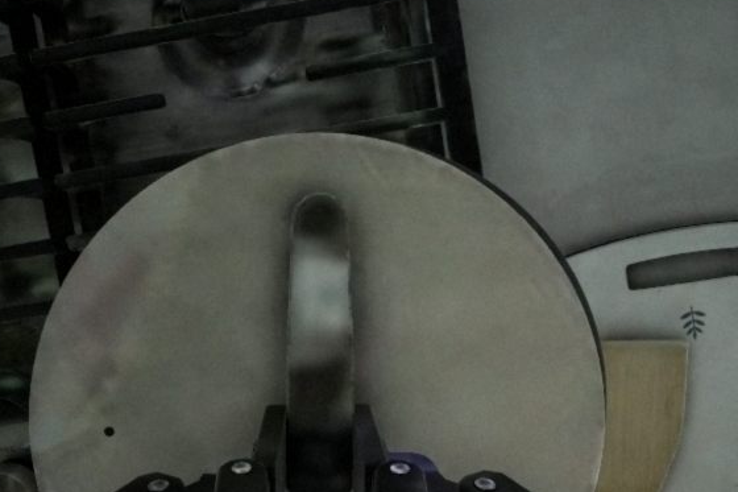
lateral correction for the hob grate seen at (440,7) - right
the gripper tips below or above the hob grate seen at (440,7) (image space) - below
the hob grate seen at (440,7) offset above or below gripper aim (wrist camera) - 0.166 meters up
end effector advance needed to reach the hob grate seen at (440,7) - 0.180 meters
